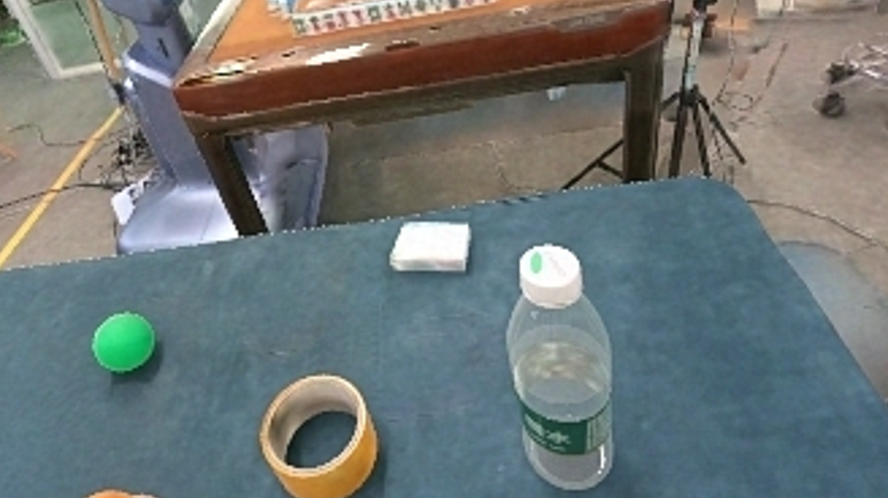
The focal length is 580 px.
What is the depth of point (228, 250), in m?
0.74
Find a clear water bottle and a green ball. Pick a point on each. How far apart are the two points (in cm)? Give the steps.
Clear water bottle: at (572, 374), depth ≈ 34.0 cm
Green ball: at (112, 342), depth ≈ 58.2 cm
Gap across the image ≈ 38.3 cm
Depth gap = 58.2 - 34.0 = 24.2 cm
Total distance = √(gap across the image² + depth gap²) = √(38.3² + 24.2²) = 45.3 cm
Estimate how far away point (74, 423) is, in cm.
57.8
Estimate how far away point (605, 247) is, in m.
0.61
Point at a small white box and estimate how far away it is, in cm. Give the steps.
Location: (445, 253)
Opposite edges: (395, 246), (467, 246)
Span in pixels = 467 - 395 = 72 px
Physical span ≈ 8.0 cm
Depth = focal length × physical span / span in pixels = 580 × 8.0 / 72 = 64.4 cm
